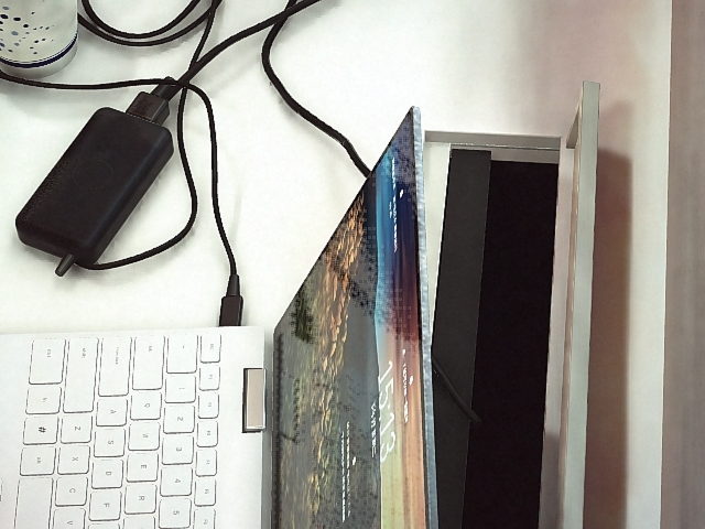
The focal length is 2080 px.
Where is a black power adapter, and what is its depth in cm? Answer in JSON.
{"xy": [105, 162], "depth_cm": 119.3}
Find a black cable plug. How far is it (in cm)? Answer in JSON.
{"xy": [235, 315], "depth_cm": 113.8}
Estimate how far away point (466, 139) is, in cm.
123.2
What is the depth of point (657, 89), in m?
1.242
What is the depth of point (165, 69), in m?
1.264
